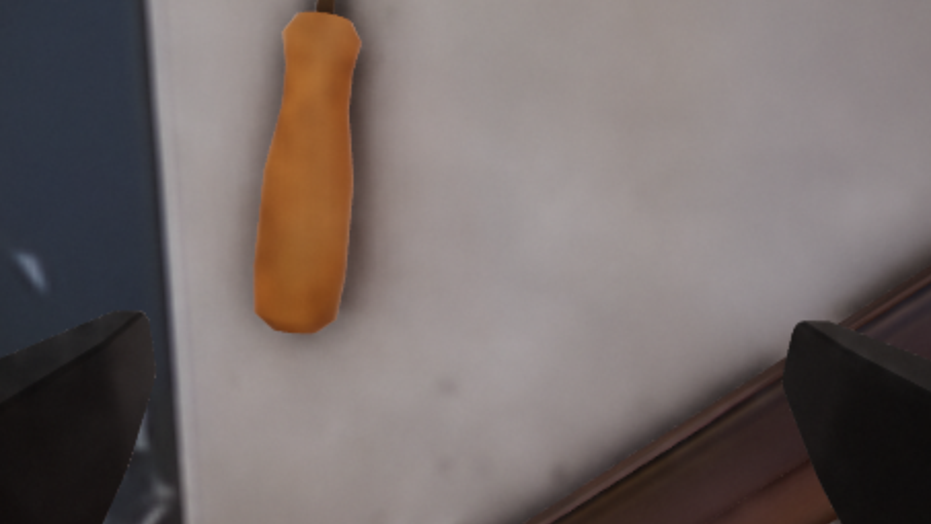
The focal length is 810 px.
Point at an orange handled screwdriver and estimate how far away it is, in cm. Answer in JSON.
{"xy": [319, 138], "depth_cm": 25.0}
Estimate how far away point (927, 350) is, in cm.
25.6
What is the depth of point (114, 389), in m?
0.096
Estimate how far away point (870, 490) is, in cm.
9.2
